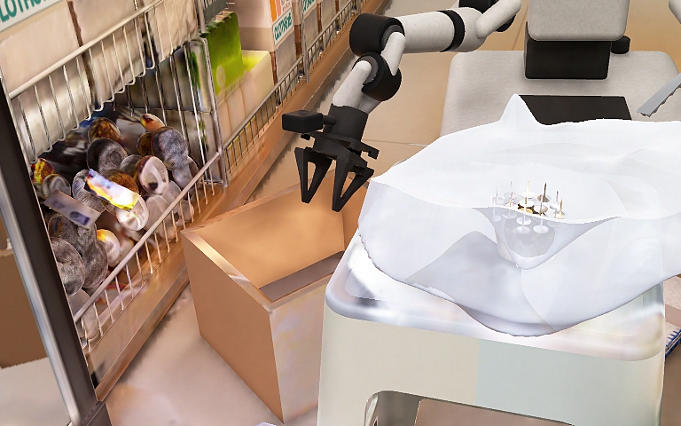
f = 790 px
The additional distance from the camera to the spot at <432, 74>, beyond the spot at <178, 342>, is 0.9 m.
The spot at <626, 336> appears at a camera distance of 0.5 m.
The spot at <263, 298> is at a depth of 1.0 m.
Seen from the camera, the spot at <269, 167> lies at a depth of 1.8 m.
The camera sees the spot at <160, 280> at a depth of 1.2 m.
From where the picture was taken, the spot at <270, 138> is about 1.7 m away.
